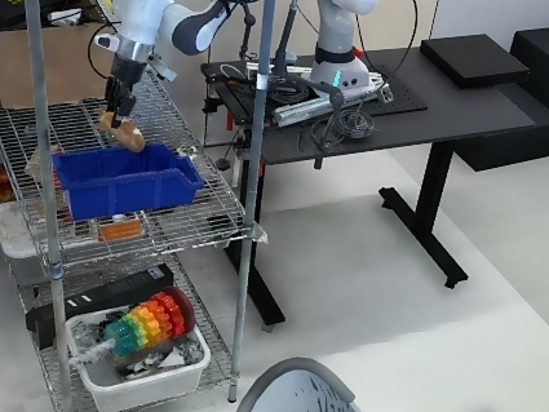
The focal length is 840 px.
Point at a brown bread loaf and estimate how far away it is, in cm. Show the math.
Pixel: (128, 129)
Edges: (104, 112), (142, 149)
Size in pixels = sqrt((142 - 104)^2 + (149 - 112)^2) = 53 px
Physical size ≈ 13.4 cm
Distance = focal length * physical size / size in pixels = 840 * 13.4 / 53 = 212.4 cm
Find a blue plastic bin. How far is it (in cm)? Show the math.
Pixel: (78, 175)
Edges: (62, 188), (196, 168)
Size in pixels = sqrt((196 - 62)^2 + (188 - 168)^2) = 135 px
Physical size ≈ 37.0 cm
Distance = focal length * physical size / size in pixels = 840 * 37.0 / 135 = 230.2 cm
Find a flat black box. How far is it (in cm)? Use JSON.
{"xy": [464, 56], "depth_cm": 308.6}
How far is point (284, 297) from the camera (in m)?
3.08
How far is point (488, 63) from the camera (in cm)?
306.7
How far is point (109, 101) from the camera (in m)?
2.08
